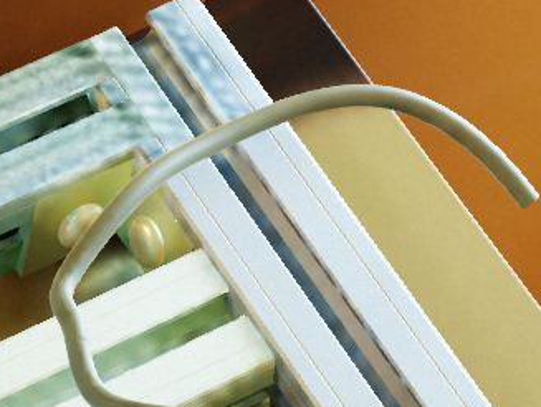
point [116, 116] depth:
0.954 metres.
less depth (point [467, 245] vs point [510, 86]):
Point [467, 245].
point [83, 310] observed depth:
0.923 metres.
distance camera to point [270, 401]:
0.940 metres.
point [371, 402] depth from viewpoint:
0.912 metres.
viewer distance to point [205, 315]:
0.937 metres.
